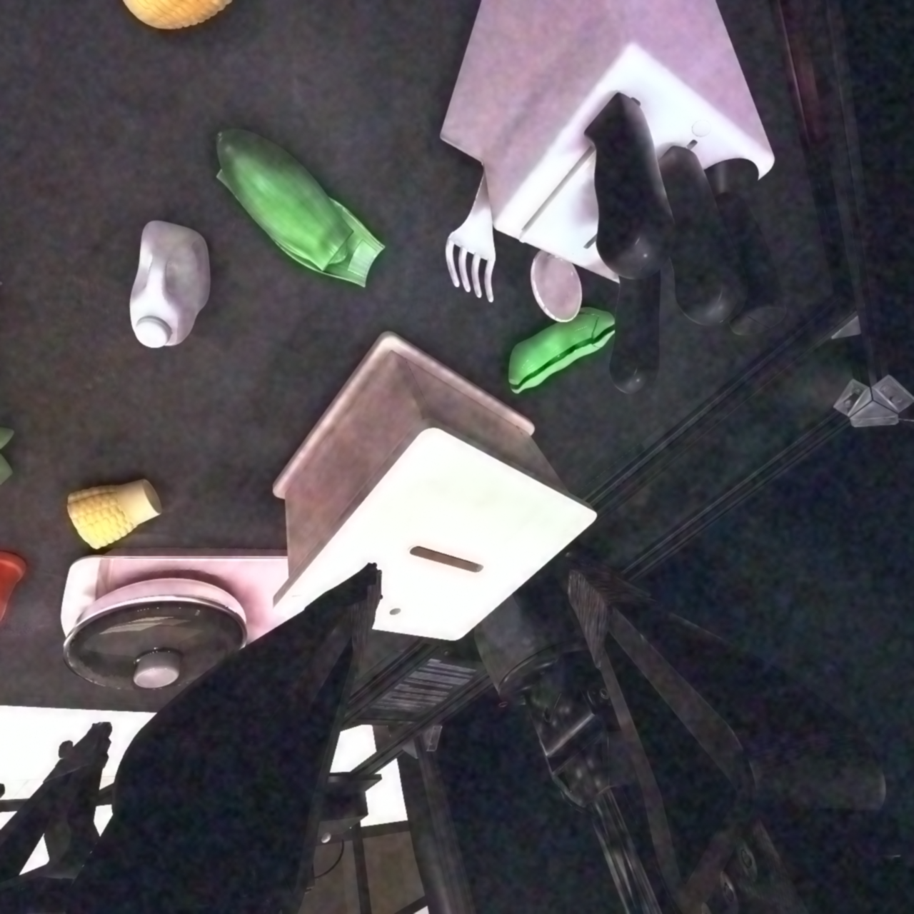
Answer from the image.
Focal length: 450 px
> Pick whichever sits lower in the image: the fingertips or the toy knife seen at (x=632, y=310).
The fingertips are lower in the image.
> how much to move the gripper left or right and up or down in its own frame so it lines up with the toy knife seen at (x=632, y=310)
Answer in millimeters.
Aligning the claw with the toy knife seen at (x=632, y=310) in the gripper's own frame takes 62 mm to the right and 68 mm up.
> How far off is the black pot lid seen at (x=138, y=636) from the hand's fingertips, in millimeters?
About 308 mm straight-line.
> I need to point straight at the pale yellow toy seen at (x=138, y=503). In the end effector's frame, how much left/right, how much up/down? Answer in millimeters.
The sideways and vertical offset from the gripper's axis to the pale yellow toy seen at (x=138, y=503) is 204 mm to the left and 59 mm down.
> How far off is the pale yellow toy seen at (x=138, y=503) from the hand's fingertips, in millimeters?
About 245 mm straight-line.
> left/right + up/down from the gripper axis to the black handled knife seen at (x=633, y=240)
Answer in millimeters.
The alignment correction needed for the black handled knife seen at (x=633, y=240) in the gripper's frame is 36 mm to the right and 96 mm up.
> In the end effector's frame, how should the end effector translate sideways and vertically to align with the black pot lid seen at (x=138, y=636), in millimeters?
You'd move 234 mm to the left and 167 mm down.
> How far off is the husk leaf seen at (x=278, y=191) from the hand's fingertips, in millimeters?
About 190 mm straight-line.
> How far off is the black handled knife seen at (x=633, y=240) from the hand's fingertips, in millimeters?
About 103 mm straight-line.
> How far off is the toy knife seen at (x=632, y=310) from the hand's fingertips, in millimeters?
About 115 mm straight-line.
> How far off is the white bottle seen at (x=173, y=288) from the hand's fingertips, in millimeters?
About 175 mm straight-line.
